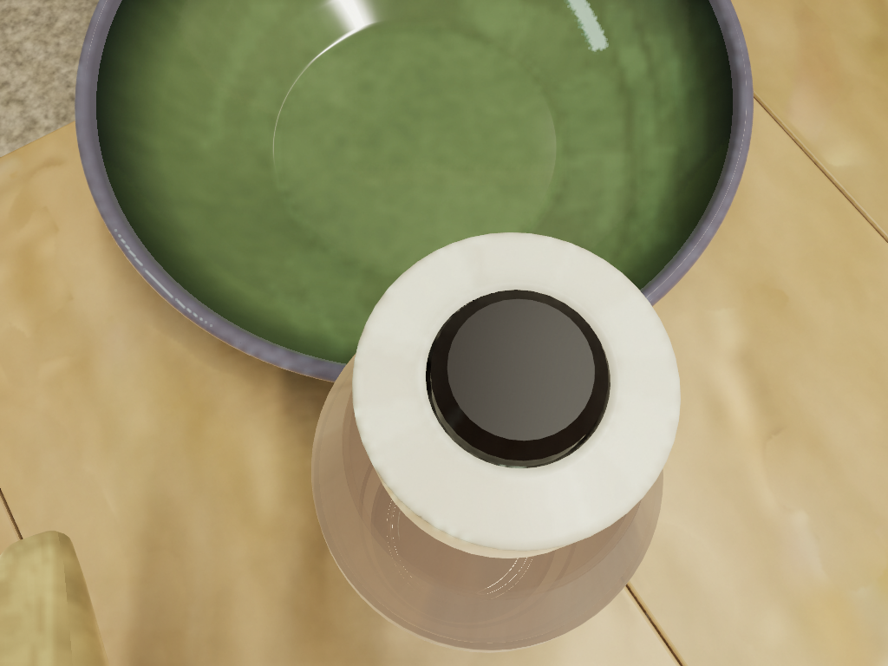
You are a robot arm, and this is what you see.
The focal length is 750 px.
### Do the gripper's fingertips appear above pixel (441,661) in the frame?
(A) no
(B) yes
(B) yes

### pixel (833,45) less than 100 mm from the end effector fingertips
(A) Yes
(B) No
(B) No

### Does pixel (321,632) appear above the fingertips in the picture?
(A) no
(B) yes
(A) no

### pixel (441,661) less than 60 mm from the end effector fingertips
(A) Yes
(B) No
(B) No

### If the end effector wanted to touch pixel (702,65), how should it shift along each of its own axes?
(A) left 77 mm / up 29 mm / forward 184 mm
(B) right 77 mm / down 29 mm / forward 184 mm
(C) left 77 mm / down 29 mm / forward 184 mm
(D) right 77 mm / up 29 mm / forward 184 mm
(D) right 77 mm / up 29 mm / forward 184 mm

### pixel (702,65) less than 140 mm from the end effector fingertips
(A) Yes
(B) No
(B) No

